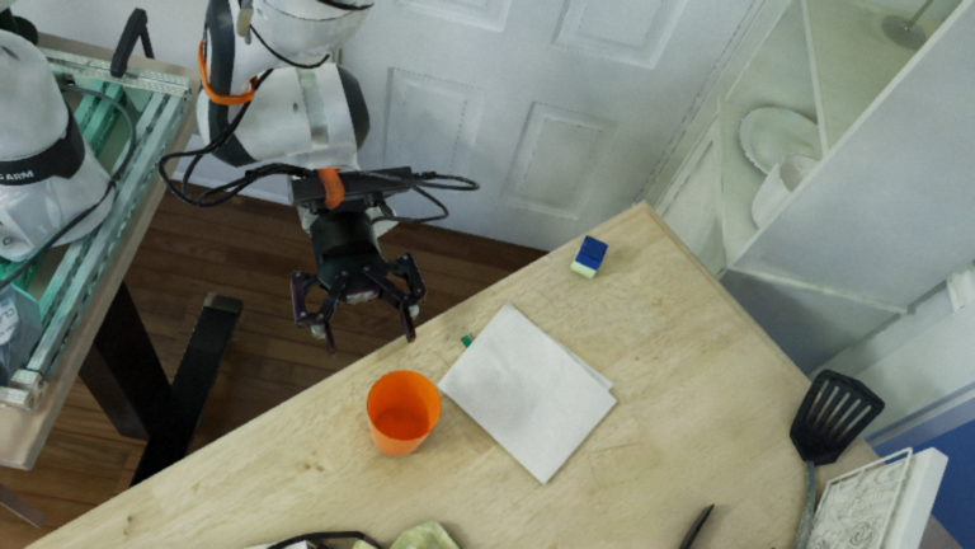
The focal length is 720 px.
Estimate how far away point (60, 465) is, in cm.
157.3
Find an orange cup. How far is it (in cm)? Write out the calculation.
Location: (394, 400)
Edges: (373, 440), (427, 379)
Apparent size = sqrt((427 - 373)^2 + (440 - 379)^2) = 81 px
Physical size: about 8.5 cm
Distance = focal length * physical size / apparent size = 720 * 8.5 / 81 = 75.6 cm
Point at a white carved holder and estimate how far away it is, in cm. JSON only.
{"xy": [867, 514], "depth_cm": 75.6}
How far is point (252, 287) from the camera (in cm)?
187.6
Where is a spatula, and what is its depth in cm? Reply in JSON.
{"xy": [824, 450], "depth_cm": 89.7}
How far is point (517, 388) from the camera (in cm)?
86.0
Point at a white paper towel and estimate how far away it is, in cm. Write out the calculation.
Location: (518, 380)
Edges: (465, 335), (583, 438)
Apparent size = sqrt((583 - 465)^2 + (438 - 335)^2) = 157 px
Physical size: about 18.6 cm
Distance = focal length * physical size / apparent size = 720 * 18.6 / 157 = 85.3 cm
